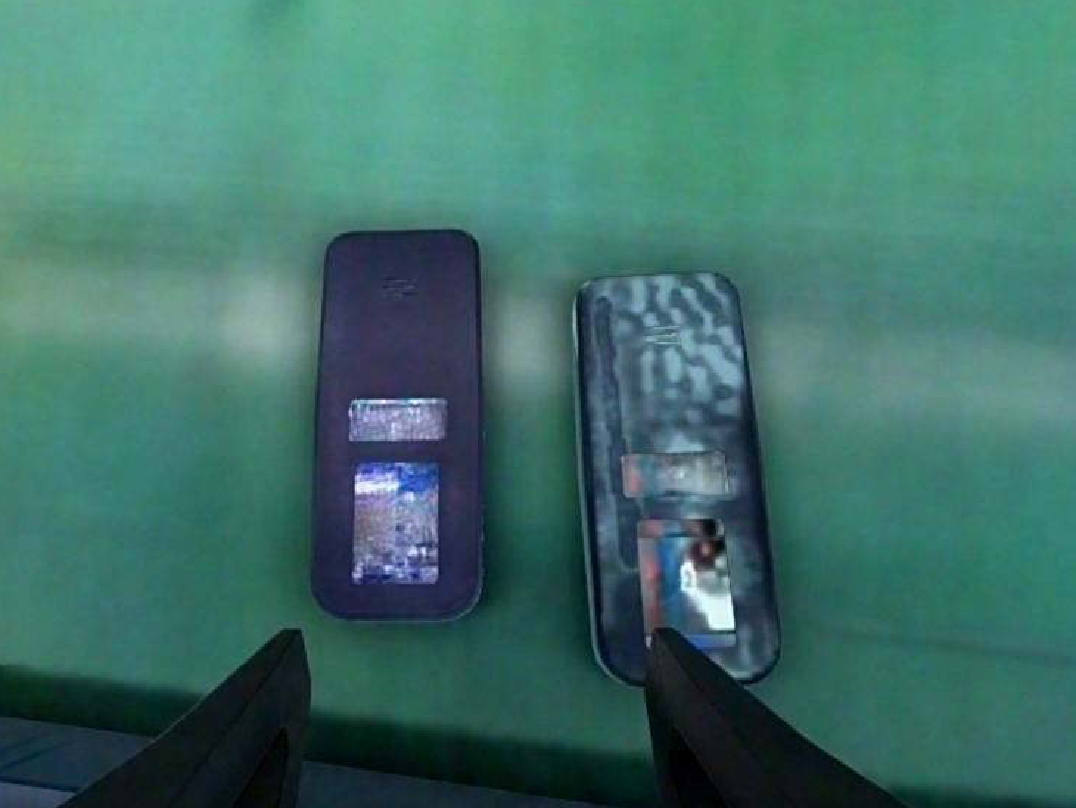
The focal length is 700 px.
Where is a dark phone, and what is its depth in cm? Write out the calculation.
Position in the image: (637, 435)
Endpoints: (579, 488), (763, 473)
Span in the image = √((763 - 579)² + (488 - 473)²) = 185 px
Actual span ≈ 4.9 cm
Depth = focal length × actual span / span in the image = 700 × 4.9 / 185 = 18.5 cm
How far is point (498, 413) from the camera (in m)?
0.21
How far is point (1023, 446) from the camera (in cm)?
20.2
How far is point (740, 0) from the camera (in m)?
0.24
